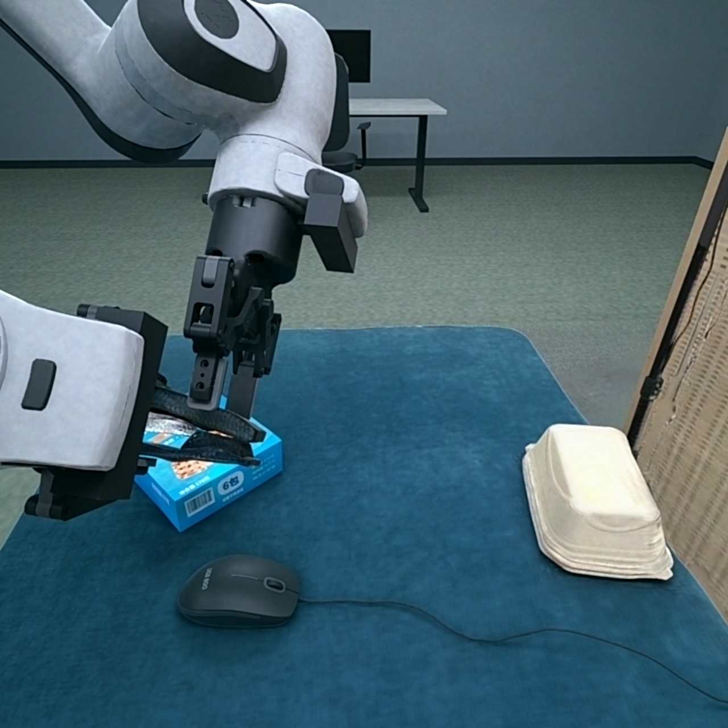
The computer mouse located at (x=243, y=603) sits 45.8 cm from the camera.
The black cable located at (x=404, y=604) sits 47.9 cm from the camera.
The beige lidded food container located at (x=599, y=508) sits 50.8 cm from the camera.
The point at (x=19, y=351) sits 22.3 cm from the camera.
